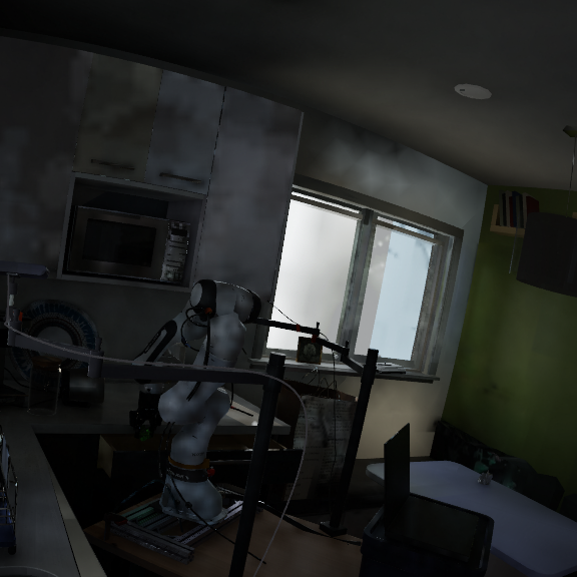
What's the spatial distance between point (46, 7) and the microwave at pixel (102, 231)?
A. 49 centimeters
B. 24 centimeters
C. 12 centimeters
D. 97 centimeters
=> D
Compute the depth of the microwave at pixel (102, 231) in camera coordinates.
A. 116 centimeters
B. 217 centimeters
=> B
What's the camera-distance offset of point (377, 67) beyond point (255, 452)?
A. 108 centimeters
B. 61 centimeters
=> A
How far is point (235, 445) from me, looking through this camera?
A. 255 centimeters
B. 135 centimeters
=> A
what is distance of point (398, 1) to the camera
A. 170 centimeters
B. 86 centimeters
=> A
